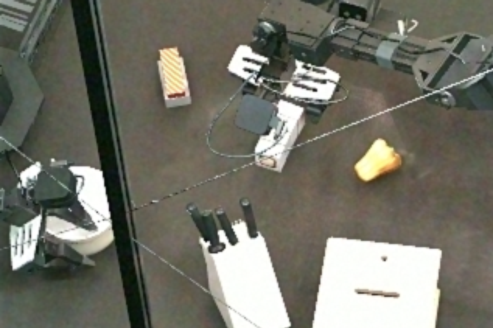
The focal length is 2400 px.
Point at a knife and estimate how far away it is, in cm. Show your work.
Position in the image: (226, 226)
Endpoints: (217, 206), (235, 245)
Size in the image = √((235 - 217)² + (245 - 206)²) = 43 px
True size ≈ 5.8 cm
Depth = focal length × true size / size in the image = 2400 × 5.8 / 43 = 323.7 cm
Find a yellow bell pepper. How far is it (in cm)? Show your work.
Position in the image: (372, 164)
Endpoints: (361, 180), (393, 147)
Size in the image = √((393 - 361)² + (180 - 147)²) = 46 px
True size ≈ 6.2 cm
Depth = focal length × true size / size in the image = 2400 × 6.2 / 46 = 323.5 cm
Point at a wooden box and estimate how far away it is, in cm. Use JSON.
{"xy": [380, 311], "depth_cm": 306.1}
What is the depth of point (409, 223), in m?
3.260
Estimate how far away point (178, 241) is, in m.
3.244
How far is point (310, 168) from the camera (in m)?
3.306
